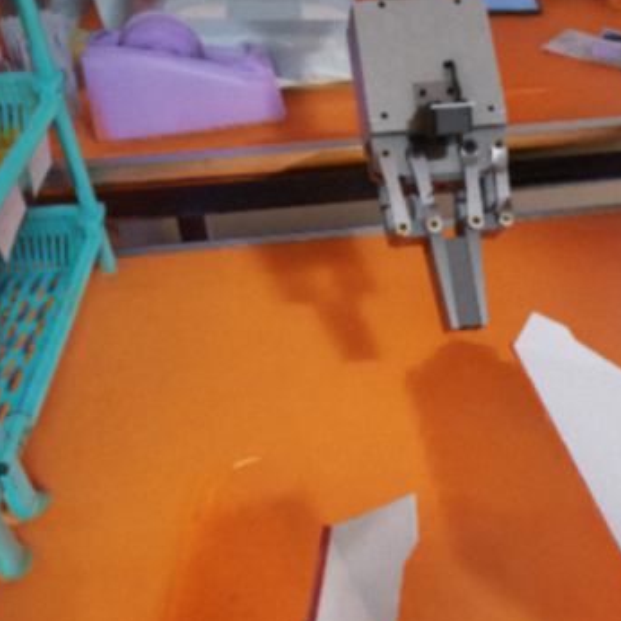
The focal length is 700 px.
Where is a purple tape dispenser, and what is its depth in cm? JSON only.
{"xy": [142, 99], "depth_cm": 69.9}
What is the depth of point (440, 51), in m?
0.456
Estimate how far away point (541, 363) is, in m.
0.435
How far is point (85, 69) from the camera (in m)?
0.676
